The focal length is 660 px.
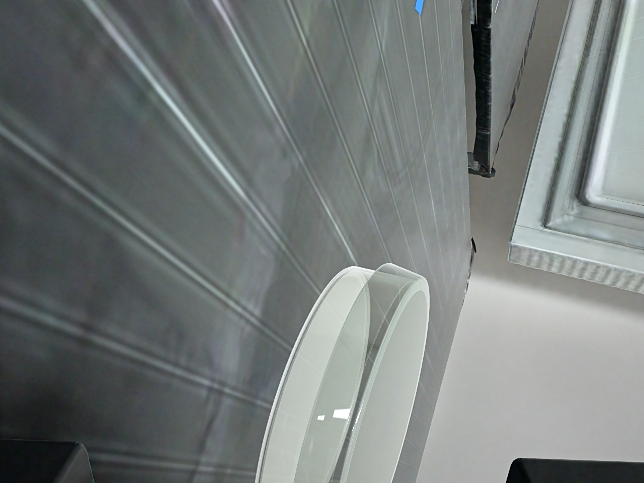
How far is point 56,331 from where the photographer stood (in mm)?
79

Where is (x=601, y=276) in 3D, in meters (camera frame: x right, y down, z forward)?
(0.195, 0.025, 0.457)

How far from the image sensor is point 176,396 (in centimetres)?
11.1

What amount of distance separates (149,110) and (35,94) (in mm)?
20

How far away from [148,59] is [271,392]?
94 mm

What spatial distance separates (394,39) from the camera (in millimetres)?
187

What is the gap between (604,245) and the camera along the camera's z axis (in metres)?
0.448

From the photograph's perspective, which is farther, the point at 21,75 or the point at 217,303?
the point at 217,303

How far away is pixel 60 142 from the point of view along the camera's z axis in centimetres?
7.2

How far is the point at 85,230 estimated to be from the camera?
7.9cm

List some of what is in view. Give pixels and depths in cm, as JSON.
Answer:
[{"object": "petri dish", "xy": [382, 345], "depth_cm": 15.8}]

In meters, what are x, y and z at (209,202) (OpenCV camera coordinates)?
(-0.018, -0.006, 0.107)

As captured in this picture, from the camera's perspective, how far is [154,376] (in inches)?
4.04

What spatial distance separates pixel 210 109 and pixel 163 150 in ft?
0.043

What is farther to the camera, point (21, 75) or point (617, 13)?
point (617, 13)

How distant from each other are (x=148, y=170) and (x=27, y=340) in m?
0.027

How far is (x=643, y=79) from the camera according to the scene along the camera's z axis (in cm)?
50.3

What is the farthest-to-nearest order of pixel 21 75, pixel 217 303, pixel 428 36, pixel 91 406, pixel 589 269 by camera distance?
pixel 589 269 > pixel 428 36 > pixel 217 303 > pixel 91 406 > pixel 21 75
